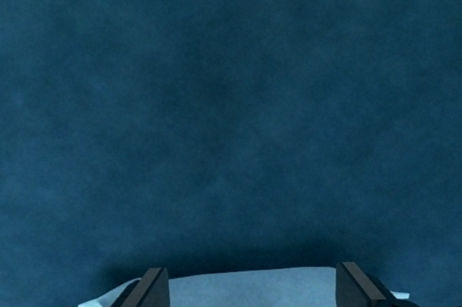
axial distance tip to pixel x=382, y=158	6.1 centimetres
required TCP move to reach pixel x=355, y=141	6.1 centimetres to the right, 6.2 centimetres up, 5.8 centimetres forward
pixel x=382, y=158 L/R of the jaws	right
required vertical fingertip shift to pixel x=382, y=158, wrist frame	5.2 centimetres up
